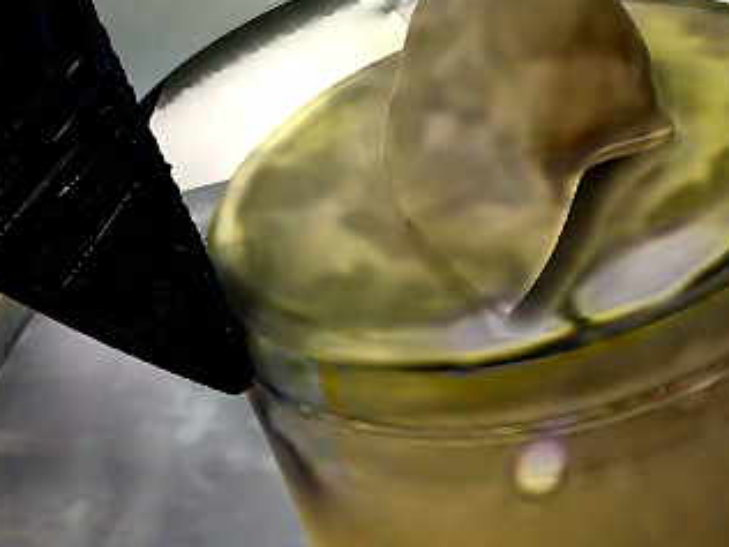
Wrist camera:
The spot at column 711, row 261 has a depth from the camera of 193mm.
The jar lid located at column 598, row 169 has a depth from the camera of 216mm.
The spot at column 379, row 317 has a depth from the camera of 203mm.
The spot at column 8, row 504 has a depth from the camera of 331mm.
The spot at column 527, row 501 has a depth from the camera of 198mm.
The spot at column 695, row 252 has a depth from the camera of 197mm.
